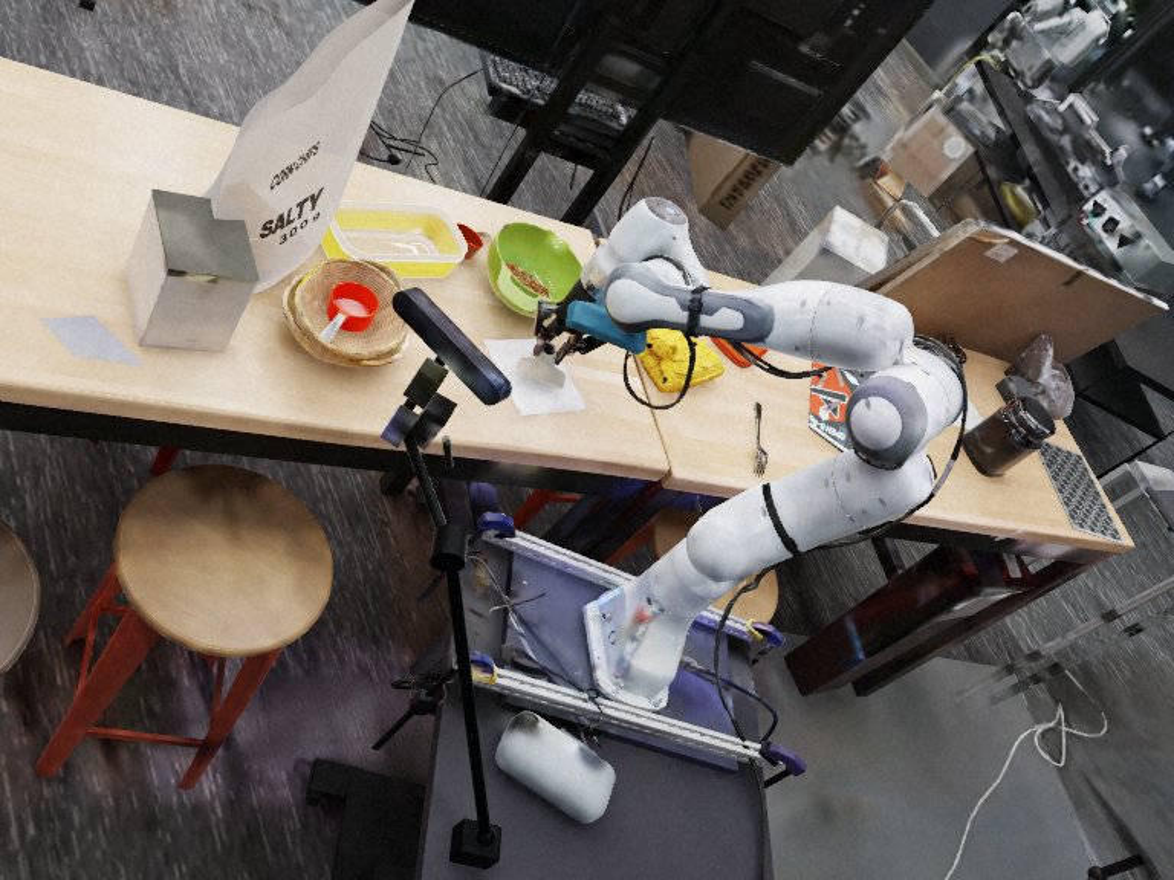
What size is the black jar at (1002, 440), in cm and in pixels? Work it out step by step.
Real span ≈ 20.4 cm
Endpoints: (972, 463), (1046, 409)
Apparent span = √((1046 − 972)² + (463 − 409)²) = 92 px
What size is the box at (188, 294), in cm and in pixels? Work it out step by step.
Real span ≈ 20.5 cm
Endpoints: (180, 349), (205, 197)
Apparent span = √((205 − 180)² + (349 − 197)²) = 154 px
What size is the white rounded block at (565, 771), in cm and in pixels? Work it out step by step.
Real span ≈ 18.2 cm
Endpoints: (505, 730), (608, 800)
Apparent span = √((608 − 505)² + (800 − 730)²) = 125 px
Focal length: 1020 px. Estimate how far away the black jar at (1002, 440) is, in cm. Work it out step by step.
Distance from the camera = focal length × real span / apparent span = 1020 × 20.4 / 92 = 226.2 cm
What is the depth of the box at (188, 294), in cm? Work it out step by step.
Distance from the camera = focal length × real span / apparent span = 1020 × 20.5 / 154 = 135.8 cm
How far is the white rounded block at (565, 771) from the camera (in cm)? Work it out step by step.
Distance from the camera = focal length × real span / apparent span = 1020 × 18.2 / 125 = 148.5 cm
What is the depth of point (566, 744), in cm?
151.2
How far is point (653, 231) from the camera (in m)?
1.481
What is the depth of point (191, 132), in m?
1.635
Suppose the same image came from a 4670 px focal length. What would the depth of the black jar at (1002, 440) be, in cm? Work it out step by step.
Distance from the camera = focal length × real span / apparent span = 4670 × 20.4 / 92 = 1035.5 cm
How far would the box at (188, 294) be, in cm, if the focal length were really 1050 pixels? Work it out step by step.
Distance from the camera = focal length × real span / apparent span = 1050 × 20.5 / 154 = 139.8 cm
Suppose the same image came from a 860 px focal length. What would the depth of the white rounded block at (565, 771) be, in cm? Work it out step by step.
Distance from the camera = focal length × real span / apparent span = 860 × 18.2 / 125 = 125.2 cm
